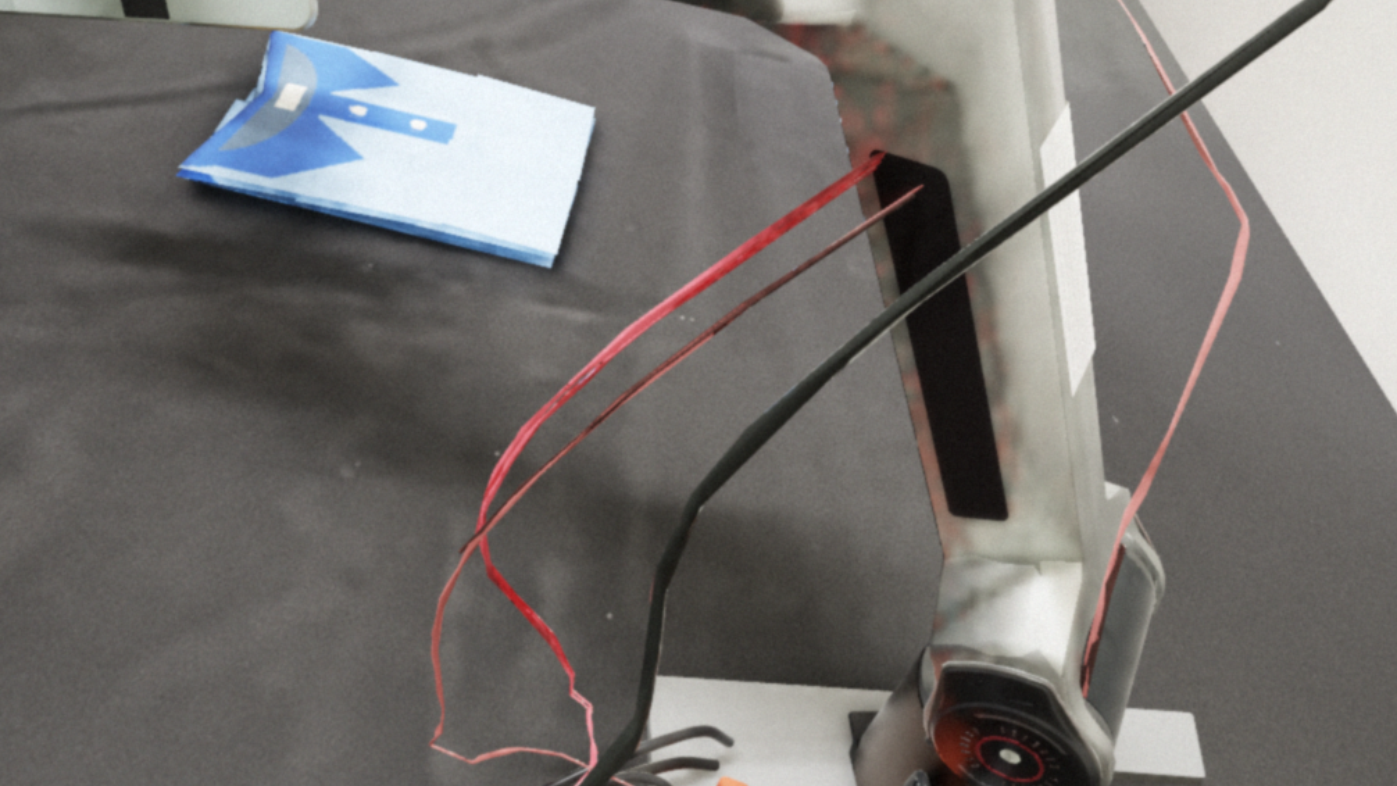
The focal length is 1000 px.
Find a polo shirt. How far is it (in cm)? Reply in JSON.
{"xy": [449, 165], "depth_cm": 61.4}
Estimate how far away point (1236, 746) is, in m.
0.514
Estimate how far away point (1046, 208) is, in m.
0.208
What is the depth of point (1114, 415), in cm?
65.0
